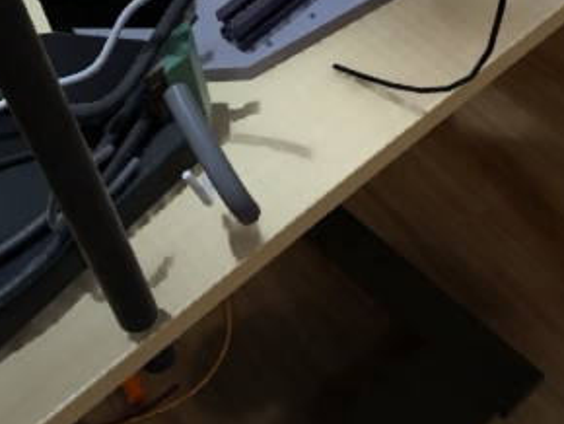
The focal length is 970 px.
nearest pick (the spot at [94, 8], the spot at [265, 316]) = spot at [94, 8]
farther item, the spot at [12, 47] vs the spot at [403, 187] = spot at [403, 187]
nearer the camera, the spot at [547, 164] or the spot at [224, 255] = spot at [224, 255]
